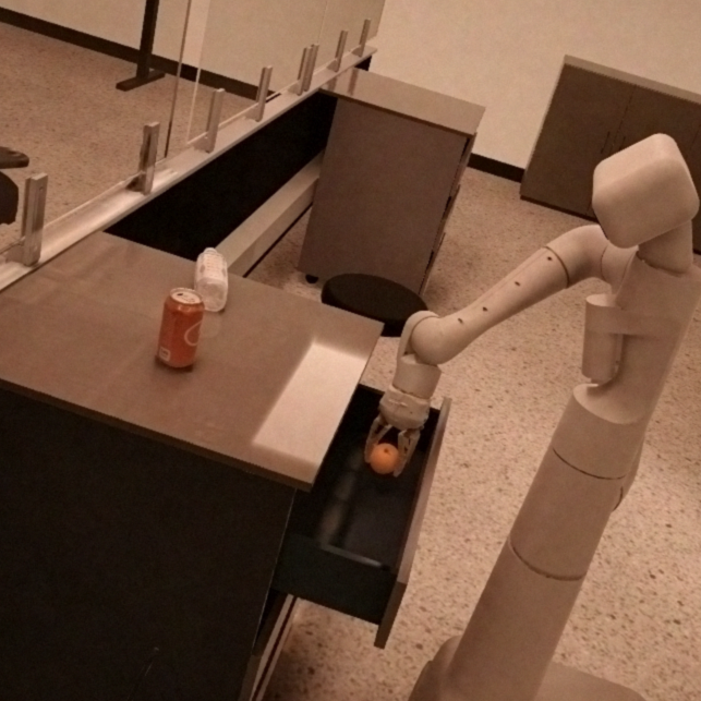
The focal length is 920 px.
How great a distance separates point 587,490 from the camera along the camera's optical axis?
60.74 inches

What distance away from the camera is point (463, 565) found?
2.62m

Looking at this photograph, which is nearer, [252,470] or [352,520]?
[252,470]

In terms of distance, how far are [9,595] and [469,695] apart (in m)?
0.87

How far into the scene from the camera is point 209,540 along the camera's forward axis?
1.44 metres

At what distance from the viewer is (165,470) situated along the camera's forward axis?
140.1cm

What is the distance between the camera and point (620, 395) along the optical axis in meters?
1.50

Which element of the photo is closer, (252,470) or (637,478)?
(252,470)

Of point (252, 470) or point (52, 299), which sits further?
point (52, 299)

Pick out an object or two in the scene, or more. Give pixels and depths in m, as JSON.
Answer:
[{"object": "soda can", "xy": [179, 343], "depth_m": 1.511}, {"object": "plastic bottle", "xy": [215, 270], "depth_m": 1.766}]

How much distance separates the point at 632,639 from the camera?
8.269ft

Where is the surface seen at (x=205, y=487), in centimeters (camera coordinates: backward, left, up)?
(-139.9, 22.0, -20.9)

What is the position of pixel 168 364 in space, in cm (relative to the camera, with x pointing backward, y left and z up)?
(-153.8, 30.4, -2.4)

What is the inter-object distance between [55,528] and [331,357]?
56.4cm

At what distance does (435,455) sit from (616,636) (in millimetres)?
1137

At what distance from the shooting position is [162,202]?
92.05 inches

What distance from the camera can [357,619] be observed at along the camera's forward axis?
2.33 m

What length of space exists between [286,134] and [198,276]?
179.4 centimetres
